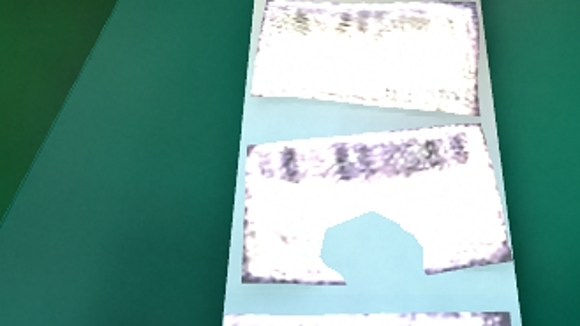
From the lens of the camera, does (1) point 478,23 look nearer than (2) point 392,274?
No

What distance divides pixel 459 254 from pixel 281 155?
0.046 metres

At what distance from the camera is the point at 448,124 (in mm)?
114

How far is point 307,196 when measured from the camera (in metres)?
0.108

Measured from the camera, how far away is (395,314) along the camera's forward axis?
0.309 ft

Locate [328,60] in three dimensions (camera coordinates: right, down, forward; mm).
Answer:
(11, -26, 124)

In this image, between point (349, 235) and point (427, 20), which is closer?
point (349, 235)

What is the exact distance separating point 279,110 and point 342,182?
25 millimetres

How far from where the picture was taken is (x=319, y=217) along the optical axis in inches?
4.18

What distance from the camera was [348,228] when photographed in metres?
0.105

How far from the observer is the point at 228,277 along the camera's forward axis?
103mm

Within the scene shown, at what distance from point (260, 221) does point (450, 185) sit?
0.142ft

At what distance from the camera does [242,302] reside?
0.100 meters

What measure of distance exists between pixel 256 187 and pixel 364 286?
3.2cm

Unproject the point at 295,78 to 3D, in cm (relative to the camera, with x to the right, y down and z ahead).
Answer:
(0.2, -2.1, 12.2)

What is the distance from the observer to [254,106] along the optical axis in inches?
4.78
